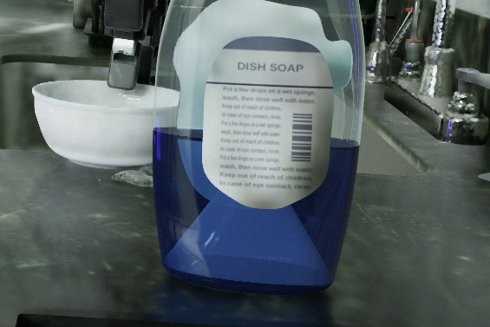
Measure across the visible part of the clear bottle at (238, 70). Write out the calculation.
True size ~ 10.6 cm
Opposite edges: (156, 64), (365, 80)
Size in the image = sqrt((365 - 156)**2 + (80 - 64)**2) = 210 px
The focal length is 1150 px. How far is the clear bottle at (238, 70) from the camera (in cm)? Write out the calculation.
Distance = focal length * true size / size in the image = 1150 * 10.6 / 210 = 58.0 cm
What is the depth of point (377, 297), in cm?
59.4
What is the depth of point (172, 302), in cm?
56.4
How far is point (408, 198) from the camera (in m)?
0.813
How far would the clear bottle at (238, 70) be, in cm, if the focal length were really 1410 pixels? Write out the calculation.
Distance = focal length * true size / size in the image = 1410 * 10.6 / 210 = 71.2 cm
